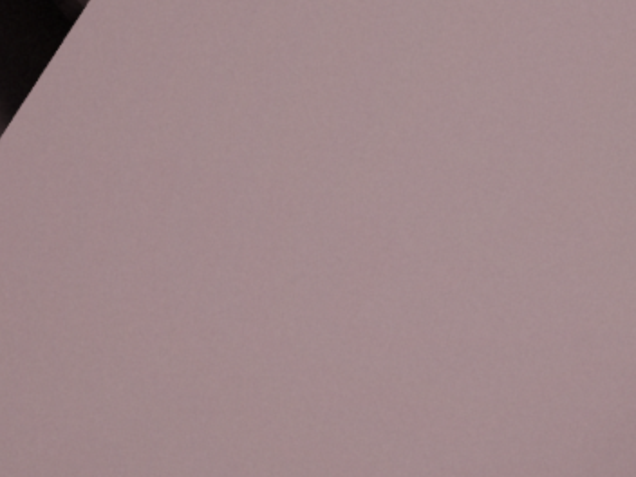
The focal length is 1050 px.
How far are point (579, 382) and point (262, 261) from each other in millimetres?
27

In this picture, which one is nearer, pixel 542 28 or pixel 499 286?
pixel 499 286

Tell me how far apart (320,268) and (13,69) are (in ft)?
0.726

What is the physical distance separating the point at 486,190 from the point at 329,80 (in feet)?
0.085

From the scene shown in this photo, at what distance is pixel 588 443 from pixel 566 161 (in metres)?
0.034

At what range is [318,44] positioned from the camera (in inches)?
4.57

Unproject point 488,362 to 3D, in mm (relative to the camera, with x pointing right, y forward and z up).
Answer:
(12, 72, -9)

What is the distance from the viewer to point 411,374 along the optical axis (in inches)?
2.81

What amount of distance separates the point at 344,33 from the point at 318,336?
0.052 m

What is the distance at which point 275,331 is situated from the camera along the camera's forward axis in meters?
0.076

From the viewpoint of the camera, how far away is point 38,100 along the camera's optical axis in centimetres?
10.9

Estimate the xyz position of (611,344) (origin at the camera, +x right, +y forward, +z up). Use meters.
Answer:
(0.021, 0.073, -0.007)

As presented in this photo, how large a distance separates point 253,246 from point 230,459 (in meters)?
0.023

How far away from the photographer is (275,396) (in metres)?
0.071

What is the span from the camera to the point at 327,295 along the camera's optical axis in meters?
0.079

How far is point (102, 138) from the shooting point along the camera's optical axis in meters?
0.102

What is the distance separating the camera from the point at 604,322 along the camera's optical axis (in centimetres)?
7.5

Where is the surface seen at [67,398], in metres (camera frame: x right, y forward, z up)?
(-0.017, 0.072, -0.011)

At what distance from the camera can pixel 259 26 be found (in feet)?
0.397
